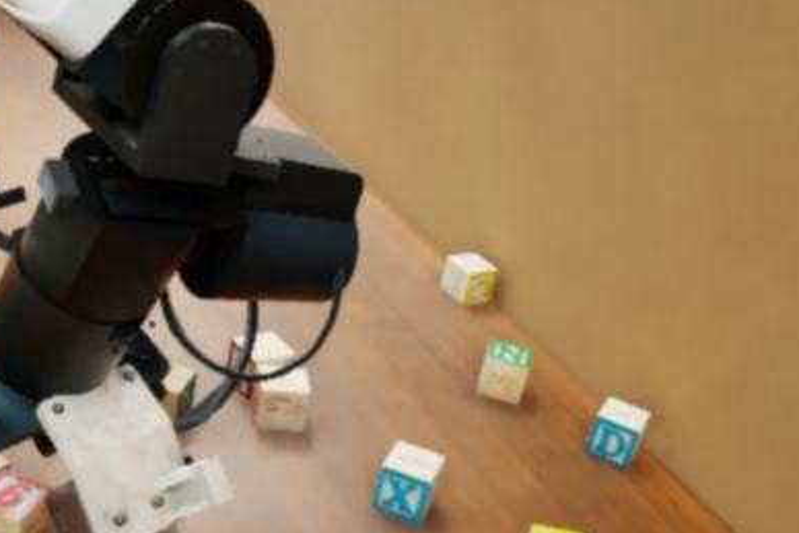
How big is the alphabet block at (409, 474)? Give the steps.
Real size ~ 4.2 cm
Edges: (396, 516), (419, 446)
Apparent size = sqrt((419 - 396)**2 + (516 - 446)**2) = 74 px
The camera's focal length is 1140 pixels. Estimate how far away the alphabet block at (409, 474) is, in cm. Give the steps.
Depth = focal length * real size / apparent size = 1140 * 4.2 / 74 = 64.7 cm
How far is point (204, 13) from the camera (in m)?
0.38
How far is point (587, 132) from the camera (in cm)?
79.9
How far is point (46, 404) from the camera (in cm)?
46.5
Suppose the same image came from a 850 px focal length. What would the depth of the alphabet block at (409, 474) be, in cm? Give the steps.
Depth = focal length * real size / apparent size = 850 * 4.2 / 74 = 48.2 cm
